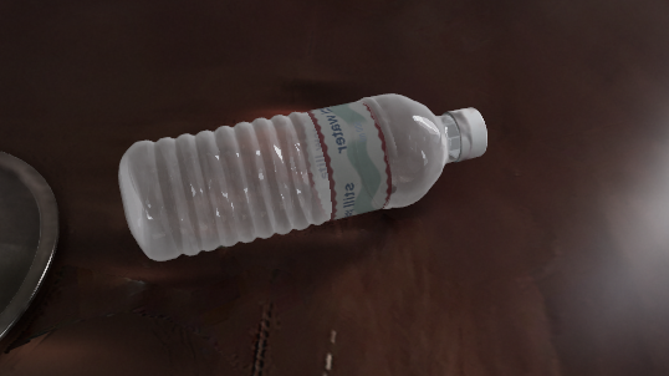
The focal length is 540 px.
The depth of the clear water bottle at (269, 177) is 0.266 meters.
Of the point at (412, 57) and the point at (534, 279), the more remote from the camera is the point at (412, 57).
Taking the point at (296, 343) as the reference, the point at (335, 62) is farther away by 0.163 meters.
The 3D distance between the clear water bottle at (269, 177) and the point at (296, 343) comes to 0.081 meters.
Measured from the camera, the point at (341, 31) is 0.457 meters away.
When the point at (42, 41) and the point at (418, 209) are compared by camera distance, the farther is the point at (42, 41).
The real-world distance between the point at (335, 62) and the point at (42, 41) is approximately 0.244 meters.
